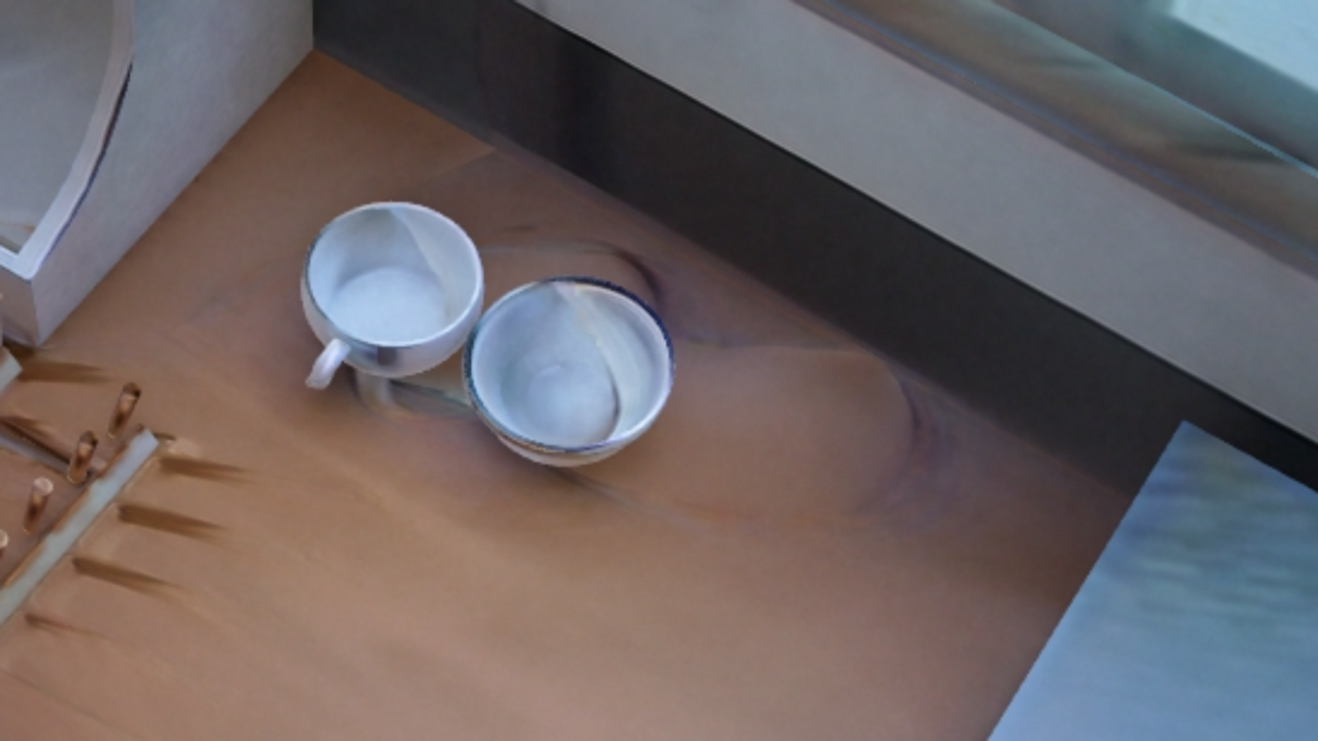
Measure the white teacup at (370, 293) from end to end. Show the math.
Actual size ~ 10.4 cm
Opposite edges: (303, 297), (483, 287)
Apparent size = sqrt((483 - 303)**2 + (297 - 287)**2) = 180 px
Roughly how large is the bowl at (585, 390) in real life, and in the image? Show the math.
Actual size ~ 11.9 cm
Opposite edges: (467, 365), (675, 365)
Apparent size = 675 - 467 = 208 px
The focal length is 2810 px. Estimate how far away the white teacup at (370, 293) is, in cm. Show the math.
Depth = focal length * actual size / apparent size = 2810 * 10.4 / 180 = 162.4 cm
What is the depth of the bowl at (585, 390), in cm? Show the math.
Depth = focal length * actual size / apparent size = 2810 * 11.9 / 208 = 160.8 cm
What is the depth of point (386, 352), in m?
1.611
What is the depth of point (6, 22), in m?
1.751
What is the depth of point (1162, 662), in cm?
136.8
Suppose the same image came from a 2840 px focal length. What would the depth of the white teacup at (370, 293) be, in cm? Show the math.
Depth = focal length * actual size / apparent size = 2840 * 10.4 / 180 = 164.1 cm
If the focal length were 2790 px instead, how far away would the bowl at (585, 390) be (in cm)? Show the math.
Depth = focal length * actual size / apparent size = 2790 * 11.9 / 208 = 159.6 cm
